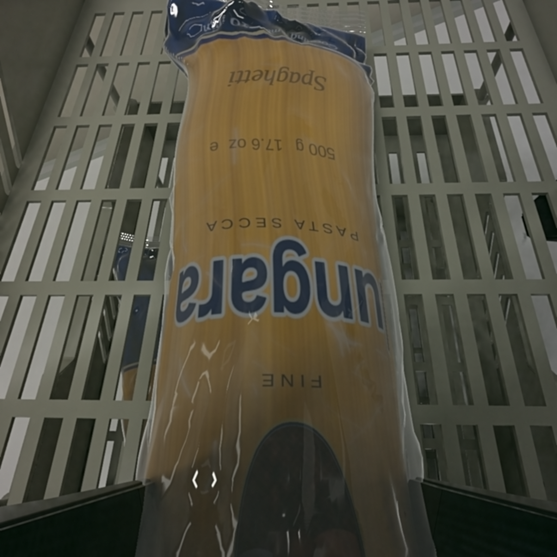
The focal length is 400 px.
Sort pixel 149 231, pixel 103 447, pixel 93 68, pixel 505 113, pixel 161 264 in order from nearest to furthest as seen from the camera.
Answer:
pixel 103 447, pixel 161 264, pixel 505 113, pixel 93 68, pixel 149 231

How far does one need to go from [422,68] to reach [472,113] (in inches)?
15.42

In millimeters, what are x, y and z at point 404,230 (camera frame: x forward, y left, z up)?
(392, -122, 47)

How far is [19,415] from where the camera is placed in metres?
0.122

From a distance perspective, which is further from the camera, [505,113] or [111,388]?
[505,113]

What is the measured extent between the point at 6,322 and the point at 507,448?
0.762 feet

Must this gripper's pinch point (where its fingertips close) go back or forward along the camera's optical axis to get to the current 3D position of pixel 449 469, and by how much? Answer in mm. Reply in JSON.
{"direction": "forward", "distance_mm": 23}

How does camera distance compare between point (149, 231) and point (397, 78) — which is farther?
point (149, 231)

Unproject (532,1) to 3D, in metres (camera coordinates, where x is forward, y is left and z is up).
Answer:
(0.189, -0.119, 0.130)

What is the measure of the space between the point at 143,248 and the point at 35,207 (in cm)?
36.2

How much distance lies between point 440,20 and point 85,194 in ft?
1.932

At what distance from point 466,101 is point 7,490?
1.315ft

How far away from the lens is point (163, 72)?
45.7 cm

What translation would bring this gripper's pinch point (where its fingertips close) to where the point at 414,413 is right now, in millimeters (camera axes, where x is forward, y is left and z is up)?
(30, -38, 2)

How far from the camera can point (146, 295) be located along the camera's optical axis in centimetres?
13.9

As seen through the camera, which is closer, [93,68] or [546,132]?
[93,68]

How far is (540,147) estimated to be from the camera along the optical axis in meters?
0.157

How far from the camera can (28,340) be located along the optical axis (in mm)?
133

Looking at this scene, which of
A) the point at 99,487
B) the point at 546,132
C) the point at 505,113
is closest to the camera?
the point at 505,113

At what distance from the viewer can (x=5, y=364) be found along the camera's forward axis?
0.357 metres

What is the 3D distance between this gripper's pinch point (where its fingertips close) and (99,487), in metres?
0.288

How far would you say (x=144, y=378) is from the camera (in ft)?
0.411

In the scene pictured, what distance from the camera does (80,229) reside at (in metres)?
0.417

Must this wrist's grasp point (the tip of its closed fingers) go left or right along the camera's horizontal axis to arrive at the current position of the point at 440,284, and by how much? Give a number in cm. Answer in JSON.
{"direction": "right", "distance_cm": 5.3}

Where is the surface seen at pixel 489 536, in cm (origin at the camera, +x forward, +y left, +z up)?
(5.5, -2.9, -3.5)

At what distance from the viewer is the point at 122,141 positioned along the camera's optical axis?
0.261 metres

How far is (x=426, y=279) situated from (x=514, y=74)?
0.111 m
